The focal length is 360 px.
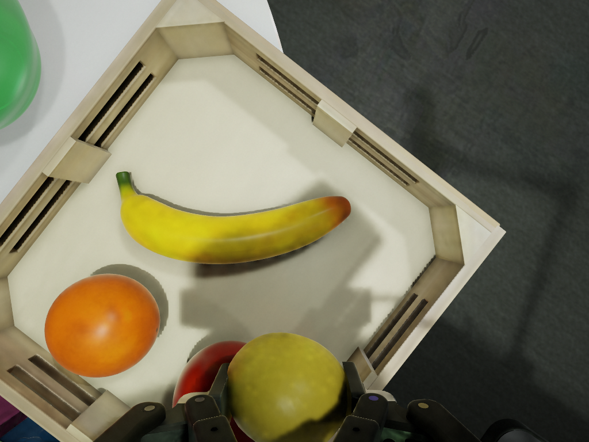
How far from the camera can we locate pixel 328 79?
1040 mm

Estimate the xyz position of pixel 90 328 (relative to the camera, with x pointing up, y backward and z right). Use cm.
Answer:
(-6.7, -22.4, -12.7)

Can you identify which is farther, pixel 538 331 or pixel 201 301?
pixel 538 331

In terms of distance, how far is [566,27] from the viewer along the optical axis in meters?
1.047

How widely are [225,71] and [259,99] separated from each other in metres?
0.036

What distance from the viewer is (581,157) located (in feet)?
3.438

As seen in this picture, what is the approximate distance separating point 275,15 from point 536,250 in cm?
101.8

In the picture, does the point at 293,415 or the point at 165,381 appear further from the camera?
the point at 165,381

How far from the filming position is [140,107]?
29.1 cm

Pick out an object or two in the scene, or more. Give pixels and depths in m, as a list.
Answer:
- orange fruit (109, 307): 0.231 m
- yellow banana (163, 233): 0.252 m
- yellow lemon (293, 377): 0.159 m

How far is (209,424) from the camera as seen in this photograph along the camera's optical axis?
123 millimetres

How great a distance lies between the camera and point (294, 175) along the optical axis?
29.3 cm

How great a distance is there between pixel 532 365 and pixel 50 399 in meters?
1.206

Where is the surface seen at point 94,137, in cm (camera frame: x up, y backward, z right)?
(6.2, -26.6, -14.8)

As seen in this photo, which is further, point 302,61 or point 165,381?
point 302,61

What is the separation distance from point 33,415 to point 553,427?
1.316m

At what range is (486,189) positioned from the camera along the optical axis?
41.15 inches

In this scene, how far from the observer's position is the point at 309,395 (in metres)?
0.157
